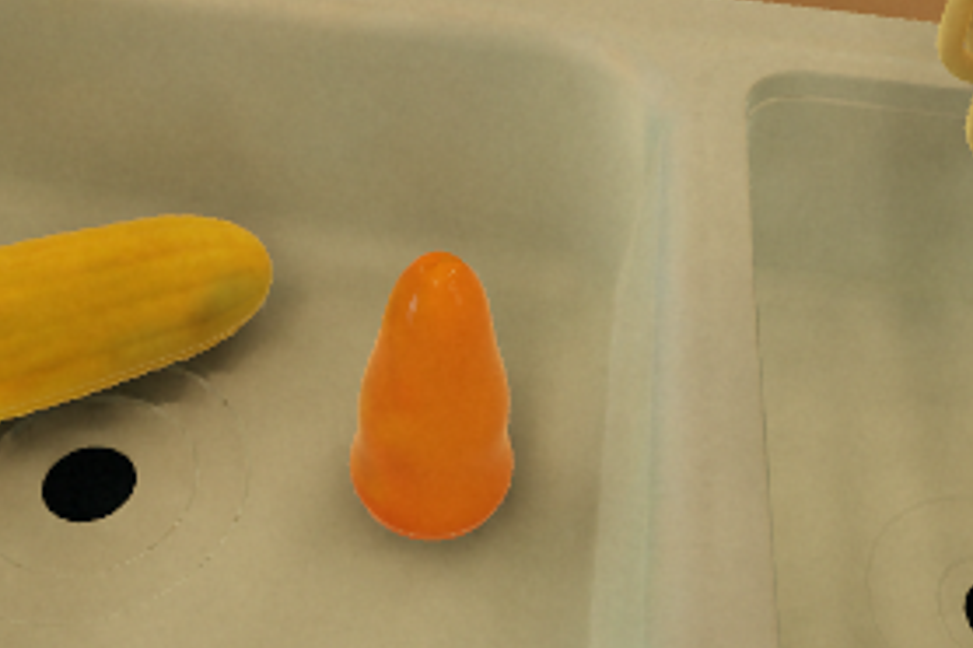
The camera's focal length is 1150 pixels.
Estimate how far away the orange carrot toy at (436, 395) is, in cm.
20.2
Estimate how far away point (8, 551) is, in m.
0.210
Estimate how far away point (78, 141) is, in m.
0.261
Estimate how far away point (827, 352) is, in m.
0.250
